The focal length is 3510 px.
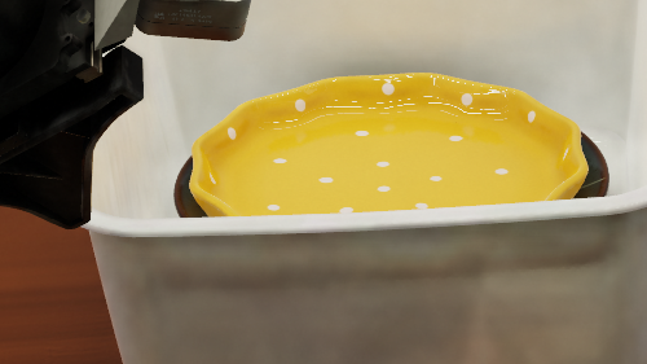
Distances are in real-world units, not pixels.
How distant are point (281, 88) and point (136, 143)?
0.526 ft

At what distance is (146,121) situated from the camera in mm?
1731

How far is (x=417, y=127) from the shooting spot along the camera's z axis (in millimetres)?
1787

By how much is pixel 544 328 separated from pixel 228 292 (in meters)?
0.139

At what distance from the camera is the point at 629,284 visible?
5.009 ft

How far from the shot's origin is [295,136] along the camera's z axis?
1782 mm

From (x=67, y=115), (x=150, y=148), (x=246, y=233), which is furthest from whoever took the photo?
(x=150, y=148)

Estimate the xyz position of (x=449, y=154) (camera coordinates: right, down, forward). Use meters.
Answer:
(0.063, -0.014, 1.755)

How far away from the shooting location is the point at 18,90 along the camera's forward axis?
1.337 meters

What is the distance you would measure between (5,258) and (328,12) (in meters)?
0.211

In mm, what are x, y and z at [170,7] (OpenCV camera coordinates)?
(-57, -65, 1302)

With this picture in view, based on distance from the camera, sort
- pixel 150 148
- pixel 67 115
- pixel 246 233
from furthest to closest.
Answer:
pixel 150 148 → pixel 246 233 → pixel 67 115

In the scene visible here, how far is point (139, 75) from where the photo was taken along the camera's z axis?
4.404 feet

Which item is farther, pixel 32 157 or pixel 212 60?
pixel 212 60

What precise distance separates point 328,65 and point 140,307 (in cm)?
32.2

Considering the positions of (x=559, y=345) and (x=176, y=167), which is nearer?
(x=559, y=345)

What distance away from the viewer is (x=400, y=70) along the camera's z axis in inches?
72.02

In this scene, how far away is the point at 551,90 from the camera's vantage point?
1829 millimetres

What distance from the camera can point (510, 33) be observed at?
1.817m

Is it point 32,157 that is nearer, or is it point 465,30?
point 32,157

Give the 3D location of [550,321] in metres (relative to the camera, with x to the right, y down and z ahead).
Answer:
(0.099, 0.061, 1.534)

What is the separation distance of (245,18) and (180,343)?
0.272m

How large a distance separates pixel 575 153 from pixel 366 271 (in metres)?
0.227
